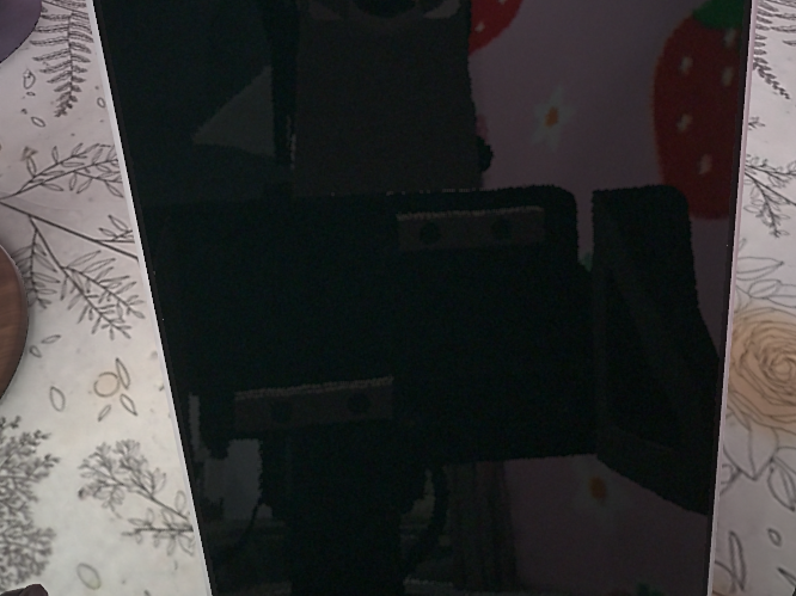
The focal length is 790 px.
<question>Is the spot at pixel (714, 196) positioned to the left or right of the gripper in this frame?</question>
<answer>right</answer>
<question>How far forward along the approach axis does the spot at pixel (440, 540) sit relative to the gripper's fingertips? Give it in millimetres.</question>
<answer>13 millimetres</answer>
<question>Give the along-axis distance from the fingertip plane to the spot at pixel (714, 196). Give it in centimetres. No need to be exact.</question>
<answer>2 centimetres</answer>
